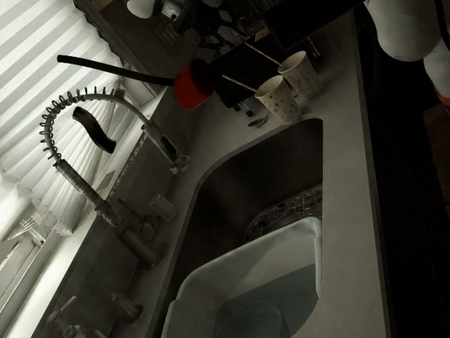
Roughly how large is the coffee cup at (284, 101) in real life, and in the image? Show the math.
True size ≈ 12.9 cm
Edge pixels: (265, 82), (299, 116)
Size in pixels = √((299 - 265)² + (116 - 82)²) = 48 px
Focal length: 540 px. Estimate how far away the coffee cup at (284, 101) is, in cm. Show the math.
Distance = focal length × true size / size in pixels = 540 × 12.9 / 48 = 145.1 cm
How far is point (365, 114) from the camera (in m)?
1.26
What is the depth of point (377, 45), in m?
1.67
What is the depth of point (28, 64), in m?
1.35
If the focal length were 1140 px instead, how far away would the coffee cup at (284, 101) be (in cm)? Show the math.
Distance = focal length × true size / size in pixels = 1140 × 12.9 / 48 = 306.4 cm
